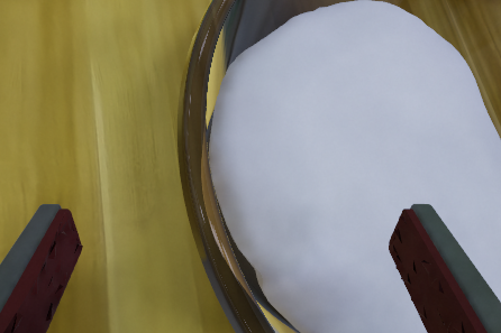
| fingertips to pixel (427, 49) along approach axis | 23 centimetres |
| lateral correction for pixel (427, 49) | Right |
